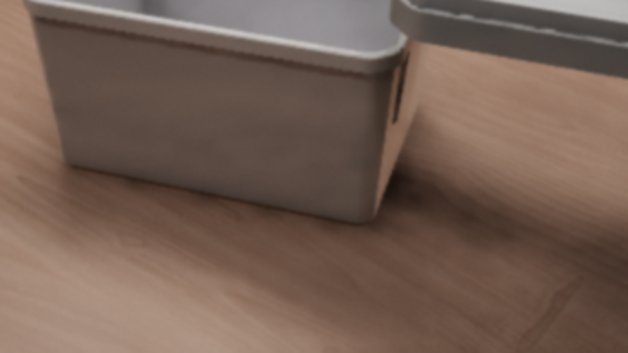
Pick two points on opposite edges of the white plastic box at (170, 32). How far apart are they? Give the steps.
Actual span ≈ 25.2 cm
Edge pixels: (22, 2), (421, 85)
Span in pixels = √((421 − 22)² + (85 − 2)²) = 408 px
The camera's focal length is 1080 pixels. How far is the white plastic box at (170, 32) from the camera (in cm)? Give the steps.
Depth = focal length × actual span ÷ span in pixels = 1080 × 25.2 ÷ 408 = 66.7 cm
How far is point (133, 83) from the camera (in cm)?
64.9
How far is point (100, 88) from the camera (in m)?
0.659
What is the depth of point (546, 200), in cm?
69.6
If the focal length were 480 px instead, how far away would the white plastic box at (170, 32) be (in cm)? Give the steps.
Depth = focal length × actual span ÷ span in pixels = 480 × 25.2 ÷ 408 = 29.6 cm
